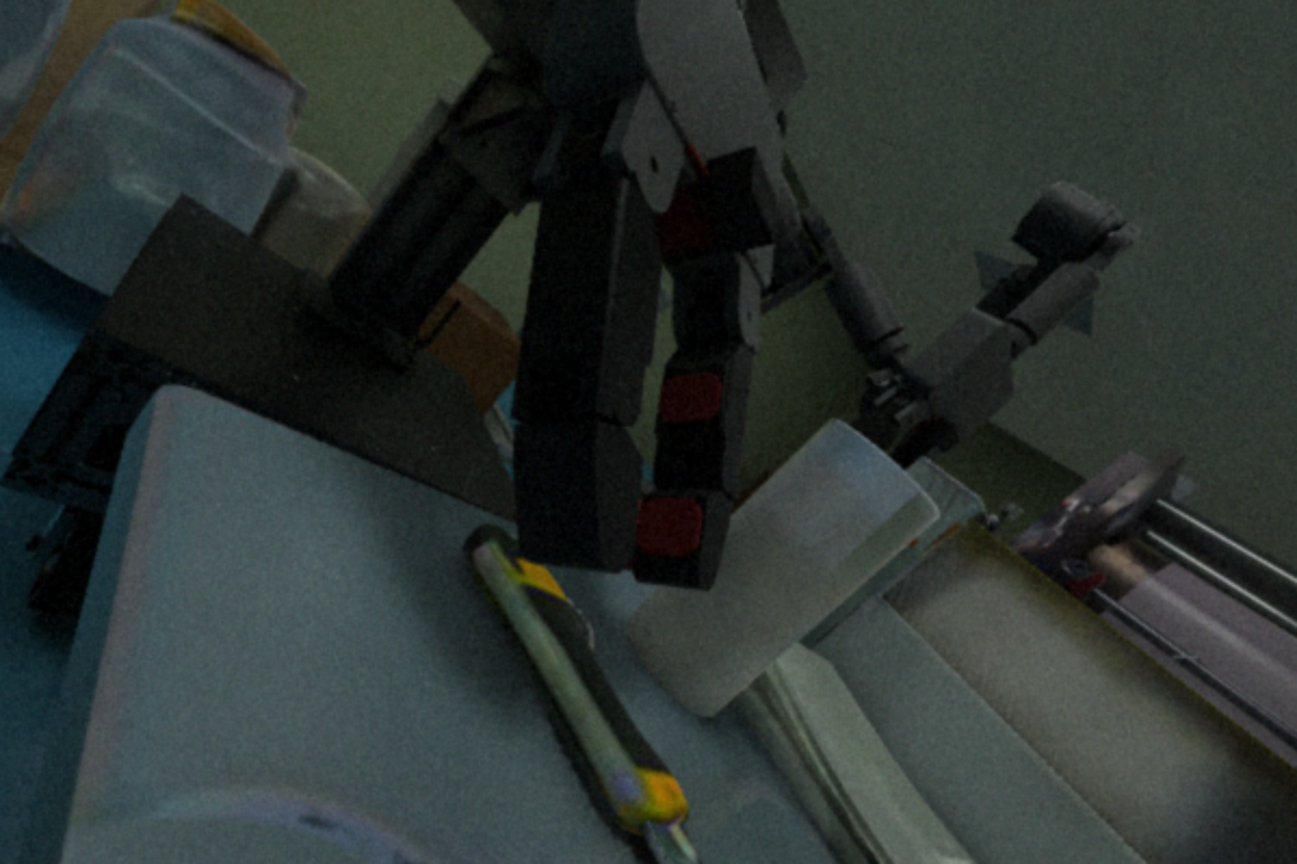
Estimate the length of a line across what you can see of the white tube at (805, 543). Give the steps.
Actual size ≈ 18.0 cm
Opposite edges: (660, 686), (891, 460)
Apparent size = √((891 − 660)² + (686 − 460)²) = 323 px
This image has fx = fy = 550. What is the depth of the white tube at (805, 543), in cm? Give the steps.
Depth = focal length × actual size / apparent size = 550 × 18.0 / 323 = 30.7 cm
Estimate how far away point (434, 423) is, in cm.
85.0
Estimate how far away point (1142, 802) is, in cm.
40.6
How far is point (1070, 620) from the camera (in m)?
0.467
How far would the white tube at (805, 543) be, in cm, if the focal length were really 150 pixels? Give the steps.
Depth = focal length × actual size / apparent size = 150 × 18.0 / 323 = 8.4 cm
